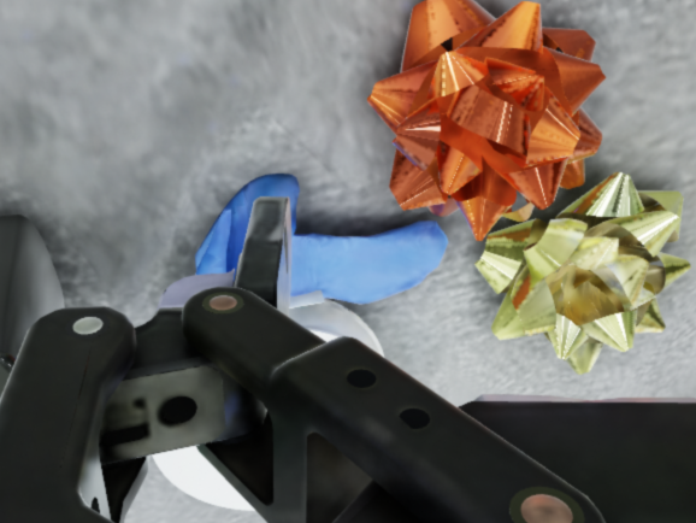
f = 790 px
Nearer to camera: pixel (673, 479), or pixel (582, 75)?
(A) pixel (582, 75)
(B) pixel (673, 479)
(B) pixel (673, 479)

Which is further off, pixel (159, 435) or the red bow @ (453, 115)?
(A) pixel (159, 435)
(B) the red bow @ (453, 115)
(B) the red bow @ (453, 115)

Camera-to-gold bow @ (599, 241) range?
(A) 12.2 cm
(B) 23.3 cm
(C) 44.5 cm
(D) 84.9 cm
(B) 23.3 cm

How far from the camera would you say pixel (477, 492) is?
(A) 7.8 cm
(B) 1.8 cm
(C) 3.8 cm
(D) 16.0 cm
(A) 7.8 cm

